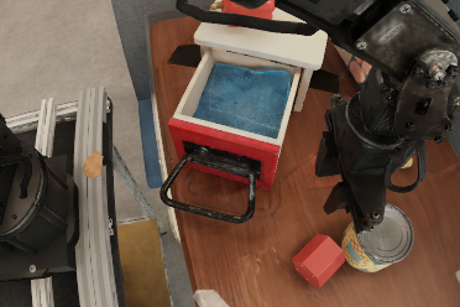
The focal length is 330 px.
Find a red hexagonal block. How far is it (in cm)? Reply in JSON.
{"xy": [315, 269], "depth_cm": 30.4}
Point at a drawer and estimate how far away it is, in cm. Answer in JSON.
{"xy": [202, 150], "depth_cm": 32.7}
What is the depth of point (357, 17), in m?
0.111
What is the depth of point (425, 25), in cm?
10.1
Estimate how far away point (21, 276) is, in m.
0.258
